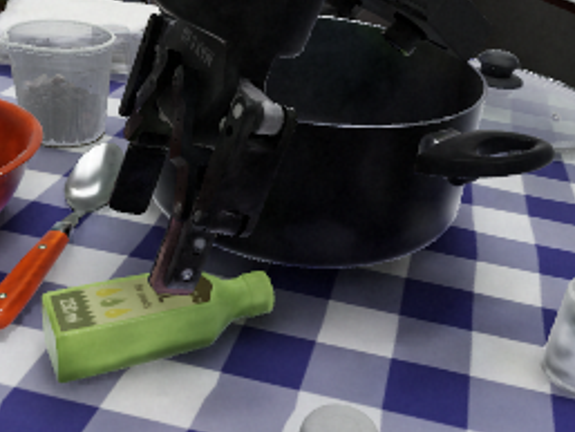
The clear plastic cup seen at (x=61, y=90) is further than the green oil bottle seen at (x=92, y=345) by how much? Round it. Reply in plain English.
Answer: 20 cm.
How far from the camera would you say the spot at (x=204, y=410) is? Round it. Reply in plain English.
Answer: Its depth is about 37 cm.
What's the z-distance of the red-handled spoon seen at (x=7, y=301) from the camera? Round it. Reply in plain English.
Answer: That's 40 cm.
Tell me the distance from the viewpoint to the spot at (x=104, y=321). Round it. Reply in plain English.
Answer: Maybe 37 cm.
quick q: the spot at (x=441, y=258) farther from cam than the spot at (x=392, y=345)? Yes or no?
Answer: yes
